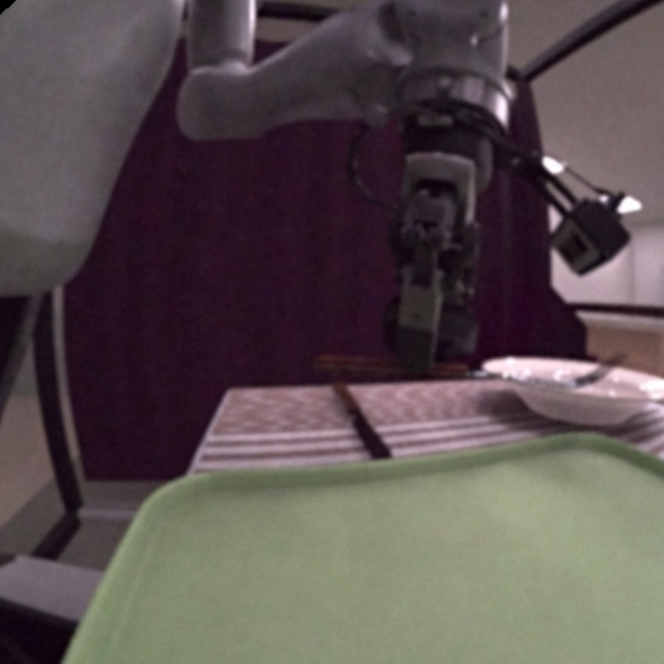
Tell me the distance between pixel column 396, row 486 and pixel column 190, row 93. Use centimeters.
46.9 centimeters.
Tell me the distance between pixel column 542, row 505 and pixel column 371, row 532. Use centimeters.
8.0 centimeters.
Tell me the distance between pixel column 325, row 109 and pixel column 493, row 103. Use centimeters.
16.3 centimeters.
Could you estimate how far pixel column 542, row 505 is from the camera? Use centimeters.
11.9 centimeters.
distance from camera to pixel column 371, row 532? Use centimeters.
11.3 centimeters.
